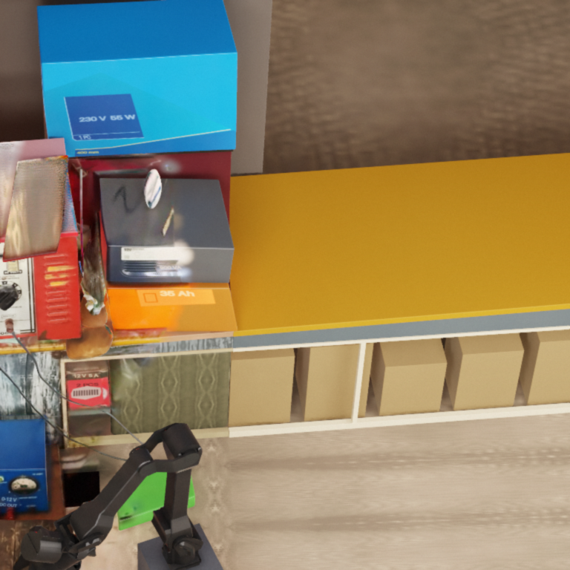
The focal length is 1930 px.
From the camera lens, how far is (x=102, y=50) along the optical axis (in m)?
4.103

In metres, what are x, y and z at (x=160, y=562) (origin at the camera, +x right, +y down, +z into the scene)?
(-0.258, 0.576, 4.010)

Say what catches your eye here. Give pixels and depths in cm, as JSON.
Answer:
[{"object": "blue carton", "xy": [119, 53], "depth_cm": 409.6}, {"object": "dark grey box", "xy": [151, 240], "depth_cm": 417.7}, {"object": "brownish-grey rectangular slab", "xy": [32, 208], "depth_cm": 403.1}, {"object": "orange battery", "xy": [186, 313], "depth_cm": 429.6}]

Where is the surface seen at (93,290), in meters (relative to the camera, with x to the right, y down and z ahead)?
(-0.424, 0.012, 4.278)

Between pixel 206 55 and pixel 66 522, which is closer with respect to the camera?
pixel 66 522

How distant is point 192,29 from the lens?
4.156m

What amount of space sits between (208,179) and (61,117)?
369 mm

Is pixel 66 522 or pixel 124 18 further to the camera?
pixel 124 18

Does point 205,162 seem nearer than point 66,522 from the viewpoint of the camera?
No

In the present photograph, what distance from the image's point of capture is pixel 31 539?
12.285 ft

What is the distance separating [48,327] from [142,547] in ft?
1.724

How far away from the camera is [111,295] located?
425.3 centimetres

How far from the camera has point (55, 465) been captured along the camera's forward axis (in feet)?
14.827

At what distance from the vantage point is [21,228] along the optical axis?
13.087 ft

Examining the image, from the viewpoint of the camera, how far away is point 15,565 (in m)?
3.929

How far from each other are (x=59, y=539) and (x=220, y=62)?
1077 millimetres

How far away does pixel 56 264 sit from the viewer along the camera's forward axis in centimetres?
405.8

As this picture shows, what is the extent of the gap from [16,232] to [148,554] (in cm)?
72.2
